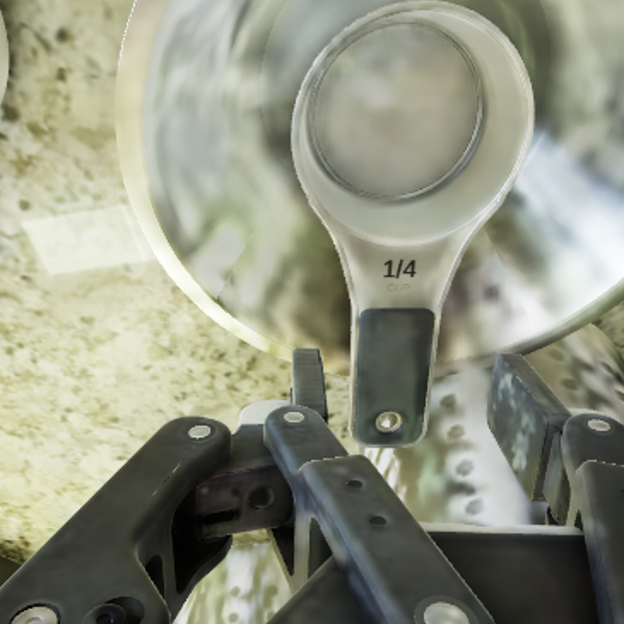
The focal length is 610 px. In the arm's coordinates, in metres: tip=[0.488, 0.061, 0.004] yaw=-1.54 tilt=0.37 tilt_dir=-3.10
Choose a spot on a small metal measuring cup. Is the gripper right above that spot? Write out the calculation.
Small metal measuring cup: pixel (387, 110)
Spot straight below the gripper: (397, 356)
Gap right in the picture ≈ -0.004 m
Gap up in the picture ≈ 0.054 m
Picture right, in the arm's axes = (cos(yaw), sin(yaw)) = (cos(-1.54), sin(-1.54)) = (0.031, -1.000)
Picture up, in the arm's axes = (-sin(yaw), cos(yaw)) = (1.000, 0.031)
Move = gap right × picture right + gap up × picture up = -0.004 × (0.031, -1.000) + 0.054 × (1.000, 0.031) = (0.054, 0.006) m
Goal = tip + move = (0.488, 0.061) + (0.054, 0.006) = (0.542, 0.067) m
Distance to move = √(0.054² + 0.006²) = 0.054 m
Lined up (within 0.02 m)? 0.054 ≥ 0.02, so no
